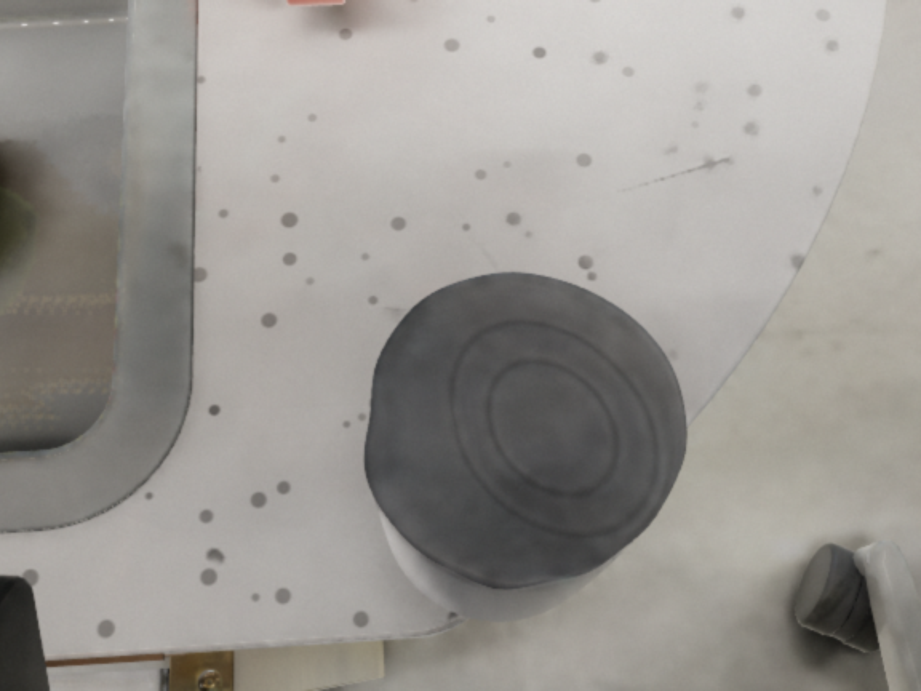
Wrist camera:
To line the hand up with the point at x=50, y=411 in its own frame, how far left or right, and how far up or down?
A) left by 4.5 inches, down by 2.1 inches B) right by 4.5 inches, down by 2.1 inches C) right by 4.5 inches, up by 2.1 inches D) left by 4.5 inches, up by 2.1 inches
A
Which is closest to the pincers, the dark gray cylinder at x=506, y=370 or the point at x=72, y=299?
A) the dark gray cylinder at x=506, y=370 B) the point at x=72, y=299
A
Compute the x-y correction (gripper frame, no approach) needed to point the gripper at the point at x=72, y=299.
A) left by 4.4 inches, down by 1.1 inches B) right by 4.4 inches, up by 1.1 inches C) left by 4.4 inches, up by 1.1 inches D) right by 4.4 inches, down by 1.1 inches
A
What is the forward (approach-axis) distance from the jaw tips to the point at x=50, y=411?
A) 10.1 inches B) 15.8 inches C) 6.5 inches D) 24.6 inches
C
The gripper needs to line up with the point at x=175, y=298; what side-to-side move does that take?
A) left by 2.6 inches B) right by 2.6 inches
A
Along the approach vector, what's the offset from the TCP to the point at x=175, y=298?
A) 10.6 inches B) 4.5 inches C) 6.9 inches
B
